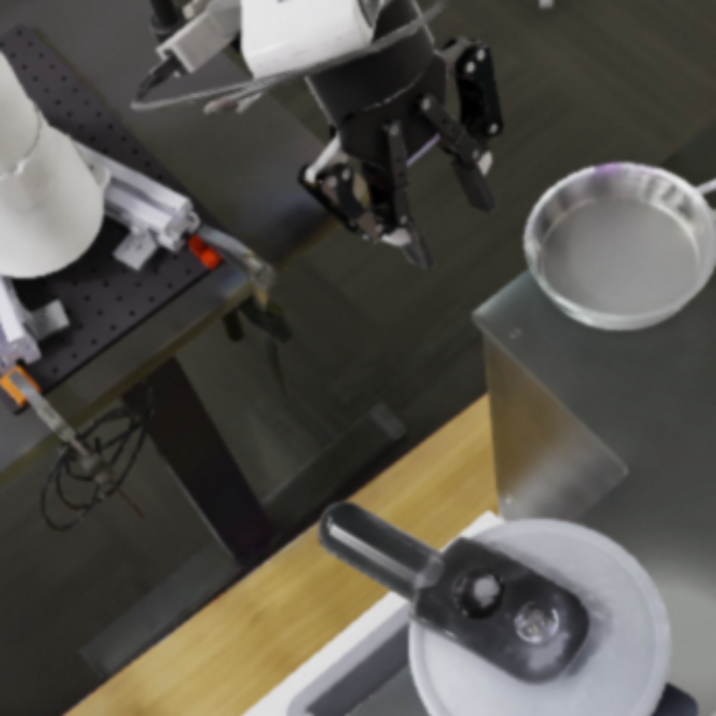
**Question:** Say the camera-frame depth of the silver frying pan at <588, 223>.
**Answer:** Roughly 0.811 meters.

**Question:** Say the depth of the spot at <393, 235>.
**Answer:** Roughly 0.755 meters.

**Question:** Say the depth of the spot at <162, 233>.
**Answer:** Roughly 1.324 meters.

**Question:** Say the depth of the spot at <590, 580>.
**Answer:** Roughly 0.598 meters.

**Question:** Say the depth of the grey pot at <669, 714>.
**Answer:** Roughly 0.574 meters.

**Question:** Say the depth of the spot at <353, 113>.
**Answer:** Roughly 0.707 meters.

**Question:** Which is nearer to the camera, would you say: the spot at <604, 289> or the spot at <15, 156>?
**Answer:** The spot at <604, 289> is in front.

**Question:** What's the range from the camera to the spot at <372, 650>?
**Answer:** I'd say 1.064 meters.

